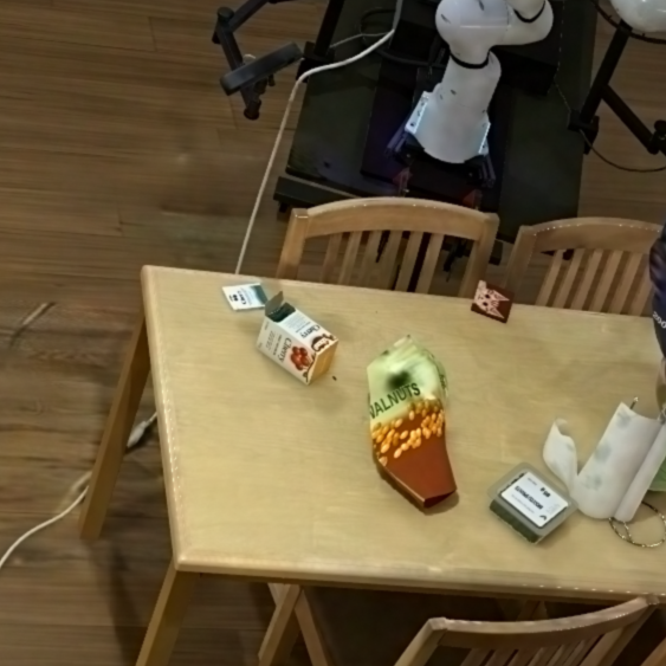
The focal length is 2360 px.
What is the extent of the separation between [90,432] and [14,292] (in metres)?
0.458

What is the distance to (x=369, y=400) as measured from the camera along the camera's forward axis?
452.6 centimetres

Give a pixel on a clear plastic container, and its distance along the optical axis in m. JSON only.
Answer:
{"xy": [519, 502], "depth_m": 4.361}

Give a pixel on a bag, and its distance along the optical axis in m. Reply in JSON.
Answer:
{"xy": [418, 437], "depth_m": 4.366}

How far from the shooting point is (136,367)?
473.8cm

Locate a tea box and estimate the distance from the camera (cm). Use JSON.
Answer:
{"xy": [298, 357], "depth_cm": 448.4}

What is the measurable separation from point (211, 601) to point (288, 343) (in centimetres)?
81.7

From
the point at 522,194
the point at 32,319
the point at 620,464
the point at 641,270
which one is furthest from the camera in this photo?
the point at 641,270

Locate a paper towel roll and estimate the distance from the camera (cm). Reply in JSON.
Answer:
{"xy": [639, 441], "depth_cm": 431.8}

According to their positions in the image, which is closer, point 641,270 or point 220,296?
point 220,296

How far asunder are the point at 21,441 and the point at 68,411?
0.153 m

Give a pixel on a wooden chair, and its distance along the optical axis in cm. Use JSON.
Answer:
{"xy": [402, 219], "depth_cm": 483.4}

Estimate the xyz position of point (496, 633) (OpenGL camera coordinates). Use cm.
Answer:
(28.0, -51.5, -403.9)

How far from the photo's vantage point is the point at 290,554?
13.731 feet

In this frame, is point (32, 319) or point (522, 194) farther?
point (32, 319)

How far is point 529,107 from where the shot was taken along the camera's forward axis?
5.296 m

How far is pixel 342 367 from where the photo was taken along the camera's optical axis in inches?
180.00

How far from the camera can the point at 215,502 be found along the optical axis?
4.227 metres

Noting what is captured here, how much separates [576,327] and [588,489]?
0.523 meters

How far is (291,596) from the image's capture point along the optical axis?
15.177ft

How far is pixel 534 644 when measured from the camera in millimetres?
4096

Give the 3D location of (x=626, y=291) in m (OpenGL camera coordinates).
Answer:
(0.631, 0.089, -5.068)
